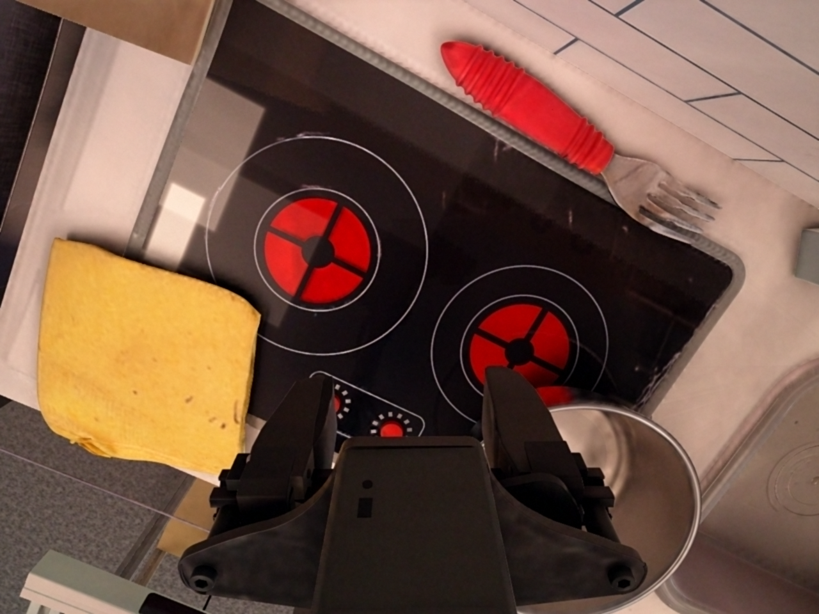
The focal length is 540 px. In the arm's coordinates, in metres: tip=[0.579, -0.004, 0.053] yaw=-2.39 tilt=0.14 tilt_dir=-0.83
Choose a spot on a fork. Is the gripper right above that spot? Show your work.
Fork: at (486, 89)
Spot straight below the gripper: (409, 314)
Error right in the picture: about 0.033 m
Error up in the picture: about 0.105 m
Picture right, in the arm's axes = (cos(yaw), sin(yaw)) = (cos(-2.39), sin(-2.39)) = (-0.731, -0.683)
Picture up, in the arm's axes = (-sin(yaw), cos(yaw)) = (0.683, -0.731)
Move = error right * picture right + error up * picture up = 0.033 * (-0.731, -0.683) + 0.105 * (0.683, -0.731) = (0.048, -0.099) m
New position = tip + move = (0.579, -0.004) + (0.048, -0.099) = (0.627, -0.103) m
Length of the move = sqrt(0.048^2 + (-0.099)^2) = 0.110 m
Lined up (within 0.02 m)? 0.110 >= 0.02, so no
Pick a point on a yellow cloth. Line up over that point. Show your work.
Yellow cloth: at (115, 344)
Spot straight below the gripper: (409, 314)
Error right in the picture: about -0.144 m
Error up in the picture: about -0.012 m
Picture right, in the arm's axes = (cos(yaw), sin(yaw)) = (cos(-2.39), sin(-2.39)) = (-0.731, -0.683)
Picture up, in the arm's axes = (-sin(yaw), cos(yaw)) = (0.683, -0.731)
Move = error right * picture right + error up * picture up = -0.144 * (-0.731, -0.683) + (-0.012) * (0.683, -0.731) = (0.097, 0.107) m
New position = tip + move = (0.579, -0.004) + (0.097, 0.107) = (0.676, 0.103) m
Length of the move = sqrt(0.097^2 + 0.107^2) = 0.144 m
Lined up already (within 0.02 m)? 0.144 >= 0.02, so no
